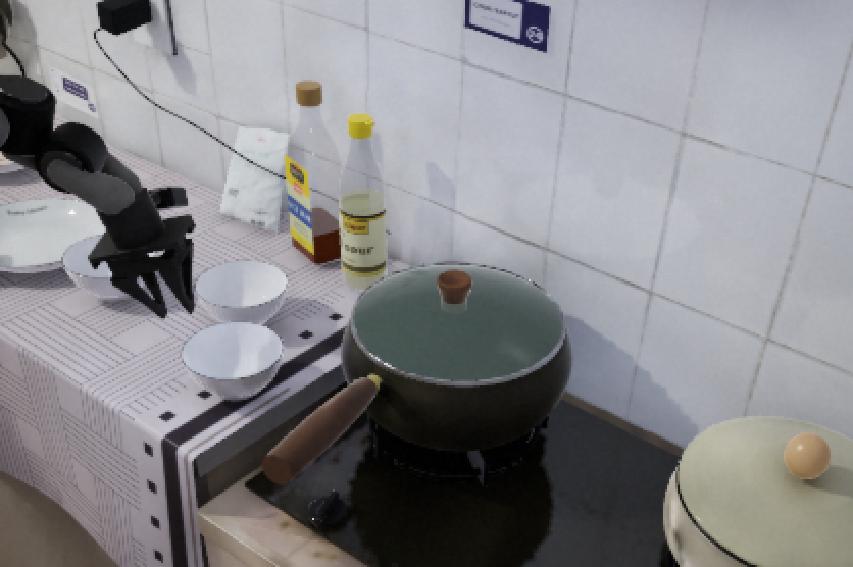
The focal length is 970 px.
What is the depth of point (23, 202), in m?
1.41
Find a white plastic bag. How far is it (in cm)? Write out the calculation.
Pixel: (249, 200)
Edge pixels: (248, 222), (267, 128)
Size in the image = √((267 - 248)² + (222 - 128)²) = 96 px
Real size ≈ 14.0 cm
Depth = focal length · real size / size in the image = 970 · 14.0 / 96 = 141.5 cm
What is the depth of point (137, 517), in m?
1.19
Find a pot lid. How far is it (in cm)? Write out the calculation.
Pixel: (519, 325)
Edge pixels: (350, 324), (565, 324)
Size in the image = 565 - 350 = 215 px
Real size ≈ 24.8 cm
Depth = focal length · real size / size in the image = 970 · 24.8 / 215 = 111.9 cm
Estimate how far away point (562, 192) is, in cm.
117.2
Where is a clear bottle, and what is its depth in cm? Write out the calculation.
Pixel: (368, 237)
Edge pixels: (339, 202), (385, 201)
Size in the image = √((385 - 339)² + (202 - 201)²) = 46 px
Real size ≈ 6.0 cm
Depth = focal length · real size / size in the image = 970 · 6.0 / 46 = 126.5 cm
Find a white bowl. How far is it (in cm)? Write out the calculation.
Pixel: (243, 368)
Edge pixels: (182, 362), (281, 362)
Size in the image = 281 - 182 = 99 px
Real size ≈ 11.8 cm
Depth = focal length · real size / size in the image = 970 · 11.8 / 99 = 115.6 cm
